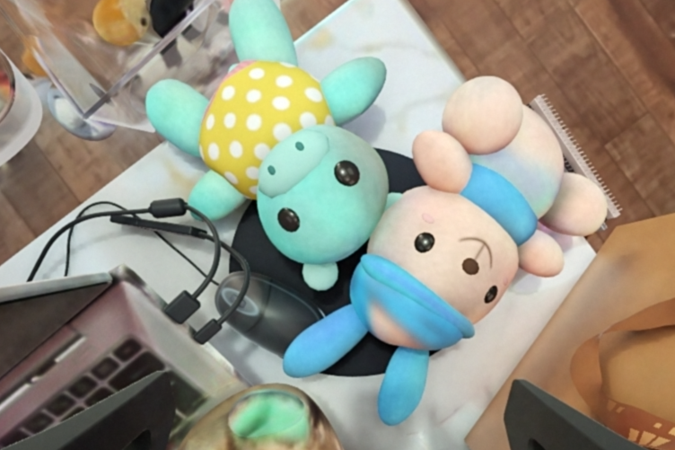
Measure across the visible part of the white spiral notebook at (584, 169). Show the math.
True size ≈ 27.4 cm
Opposite edges: (535, 97), (616, 216)
Apparent size = √((616 - 535)² + (216 - 97)²) = 144 px
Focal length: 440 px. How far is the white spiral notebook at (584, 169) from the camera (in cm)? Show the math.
Depth = focal length · true size / apparent size = 440 · 27.4 / 144 = 83.7 cm
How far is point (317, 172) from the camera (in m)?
0.252
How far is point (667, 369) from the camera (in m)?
0.195
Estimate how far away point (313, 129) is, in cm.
26.7
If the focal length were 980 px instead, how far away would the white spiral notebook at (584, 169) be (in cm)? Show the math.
Depth = focal length · true size / apparent size = 980 · 27.4 / 144 = 186.5 cm
